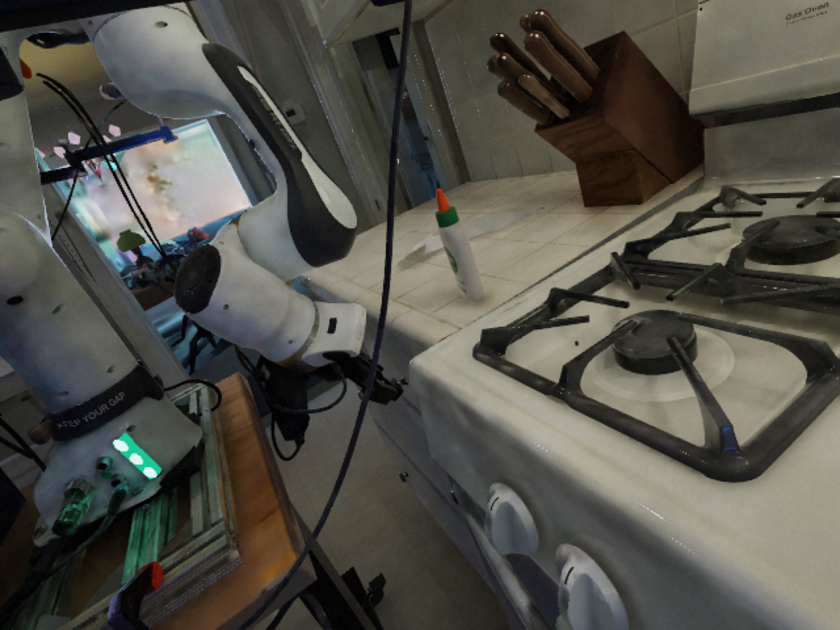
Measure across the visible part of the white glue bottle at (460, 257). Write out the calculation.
Actual size: about 10.1 cm
Endpoints: (450, 226), (475, 301)
Size in pixels = sqrt((475 - 450)^2 + (301 - 226)^2) = 79 px
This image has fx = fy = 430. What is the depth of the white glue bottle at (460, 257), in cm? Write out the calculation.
Depth = focal length * actual size / size in pixels = 430 * 10.1 / 79 = 55.0 cm
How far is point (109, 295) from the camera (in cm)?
177.4
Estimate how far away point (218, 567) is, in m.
0.453
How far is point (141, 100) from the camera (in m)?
0.462
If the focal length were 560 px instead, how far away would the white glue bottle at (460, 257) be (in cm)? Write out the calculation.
Depth = focal length * actual size / size in pixels = 560 * 10.1 / 79 = 71.6 cm
